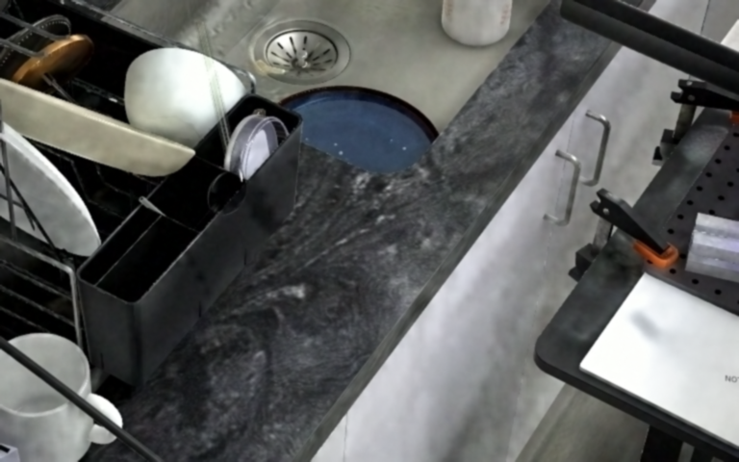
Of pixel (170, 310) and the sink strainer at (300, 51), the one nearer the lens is pixel (170, 310).
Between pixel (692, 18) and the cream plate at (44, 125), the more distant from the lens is pixel (692, 18).
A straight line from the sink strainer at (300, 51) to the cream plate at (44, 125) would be 0.74 m long.
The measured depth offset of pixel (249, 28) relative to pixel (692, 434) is 0.40 m.
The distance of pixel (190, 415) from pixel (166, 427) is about 0.02 m.
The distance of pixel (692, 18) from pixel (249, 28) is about 0.59 m.
